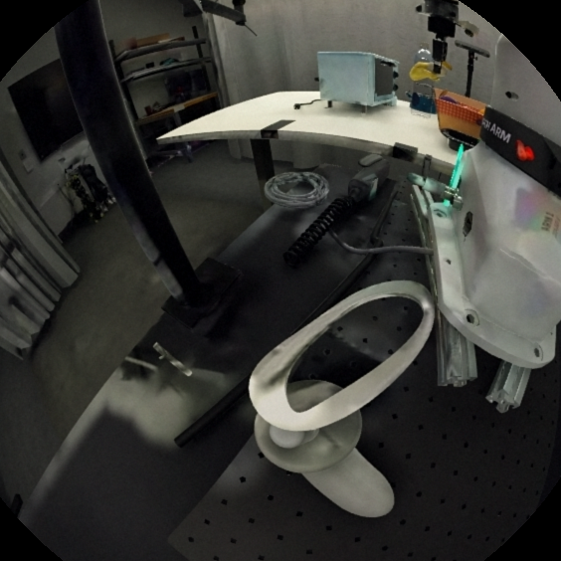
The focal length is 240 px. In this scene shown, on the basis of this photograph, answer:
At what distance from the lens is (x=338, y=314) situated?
0.457ft

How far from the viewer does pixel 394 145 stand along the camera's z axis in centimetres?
38.4

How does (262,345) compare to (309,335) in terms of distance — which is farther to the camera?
(262,345)

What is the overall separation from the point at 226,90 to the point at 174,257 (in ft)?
7.191

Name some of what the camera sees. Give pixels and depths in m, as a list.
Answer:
- light blue toaster oven [357,85]: 0.510 m
- black rod [226,404]: 0.171 m
- banana [423,70]: 0.378 m

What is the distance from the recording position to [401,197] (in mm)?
335

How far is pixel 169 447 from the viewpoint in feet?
0.518

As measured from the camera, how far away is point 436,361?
0.171m

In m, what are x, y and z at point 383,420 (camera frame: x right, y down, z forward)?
(0.081, 0.107, 0.149)

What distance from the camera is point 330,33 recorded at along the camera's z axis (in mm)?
928

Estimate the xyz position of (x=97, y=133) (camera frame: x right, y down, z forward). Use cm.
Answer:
(-11.9, -9.9, 10.2)

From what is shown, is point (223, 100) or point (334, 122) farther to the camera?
point (223, 100)

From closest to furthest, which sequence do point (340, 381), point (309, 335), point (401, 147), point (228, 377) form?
point (309, 335) → point (340, 381) → point (228, 377) → point (401, 147)

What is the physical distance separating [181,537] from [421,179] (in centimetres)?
38.3

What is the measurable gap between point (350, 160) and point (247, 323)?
180.8 cm

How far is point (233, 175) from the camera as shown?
6.794 ft

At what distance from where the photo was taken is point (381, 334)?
197mm

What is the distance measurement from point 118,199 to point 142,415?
0.648 ft
